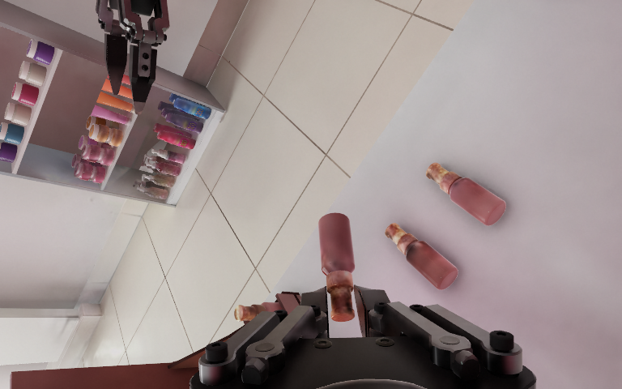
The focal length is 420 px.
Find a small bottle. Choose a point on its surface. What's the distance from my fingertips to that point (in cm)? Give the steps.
Where the fingertips would meet: pixel (340, 289), depth ≈ 23.0 cm
Small bottle: pixel (331, 237), depth ≈ 23.4 cm
Forward = object depth - fingertip depth = 23.4 - 23.0 = 0.4 cm
Right of the fingertips ≈ -0.5 cm
Down from the fingertips ≈ -2.8 cm
Straight-line distance = sqrt(forward^2 + right^2 + down^2) = sqrt(0.4^2 + (-0.5)^2 + (-2.8)^2) = 2.9 cm
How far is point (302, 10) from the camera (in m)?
1.799
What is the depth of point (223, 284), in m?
1.808
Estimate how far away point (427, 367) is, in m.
0.117
